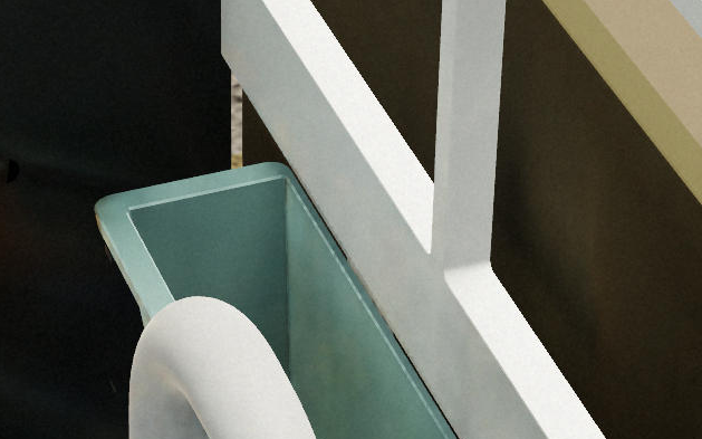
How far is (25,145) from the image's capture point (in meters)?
0.829

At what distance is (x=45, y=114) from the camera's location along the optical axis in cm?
82.6

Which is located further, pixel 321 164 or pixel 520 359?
pixel 321 164

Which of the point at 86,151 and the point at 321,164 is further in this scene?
the point at 86,151

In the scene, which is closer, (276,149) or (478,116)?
(478,116)

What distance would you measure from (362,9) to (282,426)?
1.428 ft

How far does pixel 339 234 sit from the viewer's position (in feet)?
2.515

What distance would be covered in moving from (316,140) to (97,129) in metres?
0.089

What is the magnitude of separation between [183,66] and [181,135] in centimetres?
2.3

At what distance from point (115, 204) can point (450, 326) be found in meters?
0.115

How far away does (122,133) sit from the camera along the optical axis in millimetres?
839

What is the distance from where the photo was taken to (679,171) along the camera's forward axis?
814mm

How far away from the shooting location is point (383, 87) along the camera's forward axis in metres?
1.027

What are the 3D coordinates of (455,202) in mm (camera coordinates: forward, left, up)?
(687, -23, 4)

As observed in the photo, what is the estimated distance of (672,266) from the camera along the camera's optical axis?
2.719ft

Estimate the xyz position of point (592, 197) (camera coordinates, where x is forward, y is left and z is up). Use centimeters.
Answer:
(87.3, -6.8, 0.6)

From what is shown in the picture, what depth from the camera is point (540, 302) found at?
92.9cm
